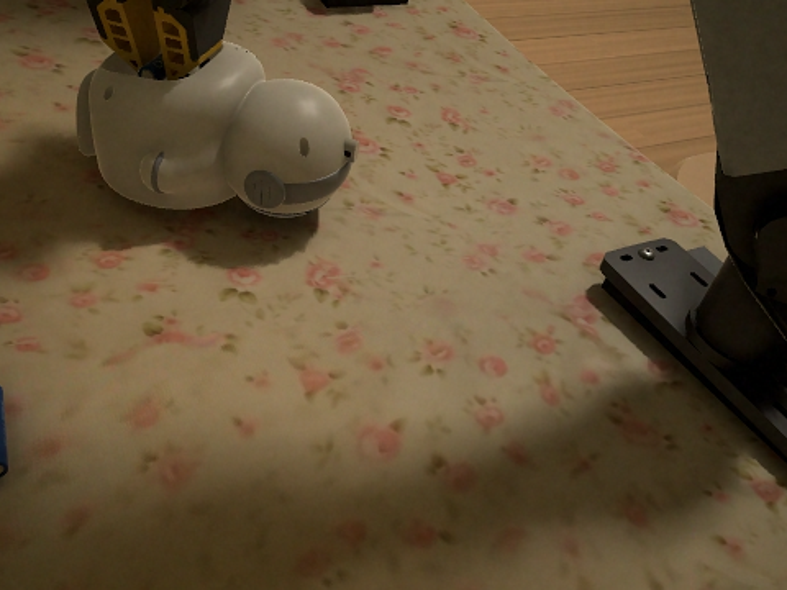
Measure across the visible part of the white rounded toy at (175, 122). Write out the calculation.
Actual span ≈ 18.0 cm
Opposite edges: (75, 115), (352, 137)
Span in pixels = sqrt((352 - 75)^2 + (137 - 115)^2) = 278 px
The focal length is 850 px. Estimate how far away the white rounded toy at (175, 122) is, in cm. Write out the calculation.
Depth = focal length * actual span / span in pixels = 850 * 18.0 / 278 = 55.0 cm
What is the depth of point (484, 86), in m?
0.81
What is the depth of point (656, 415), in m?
0.51
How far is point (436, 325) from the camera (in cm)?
53.1
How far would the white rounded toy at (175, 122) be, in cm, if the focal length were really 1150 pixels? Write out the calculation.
Depth = focal length * actual span / span in pixels = 1150 * 18.0 / 278 = 74.5 cm
